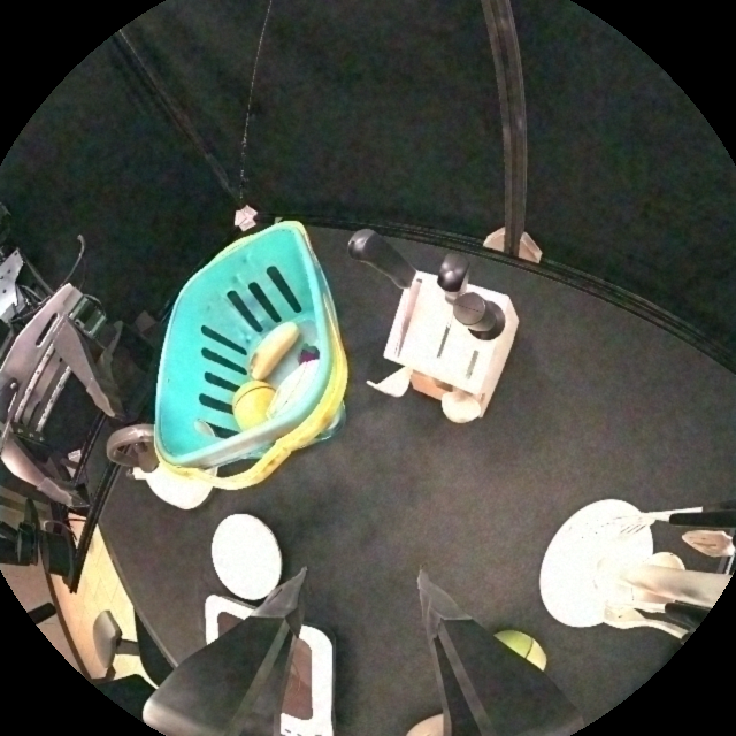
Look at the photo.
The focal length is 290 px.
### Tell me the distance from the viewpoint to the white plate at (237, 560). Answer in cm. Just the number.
24.7

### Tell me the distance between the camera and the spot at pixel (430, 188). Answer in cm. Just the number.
31.9

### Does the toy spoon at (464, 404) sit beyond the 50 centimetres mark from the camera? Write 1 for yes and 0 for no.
0

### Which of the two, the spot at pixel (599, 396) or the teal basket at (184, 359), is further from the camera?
teal basket at (184, 359)

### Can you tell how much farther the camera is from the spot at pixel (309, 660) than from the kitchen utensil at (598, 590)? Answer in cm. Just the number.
5.5

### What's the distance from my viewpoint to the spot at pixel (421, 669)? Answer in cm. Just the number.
15.6

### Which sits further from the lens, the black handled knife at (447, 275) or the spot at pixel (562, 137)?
spot at pixel (562, 137)

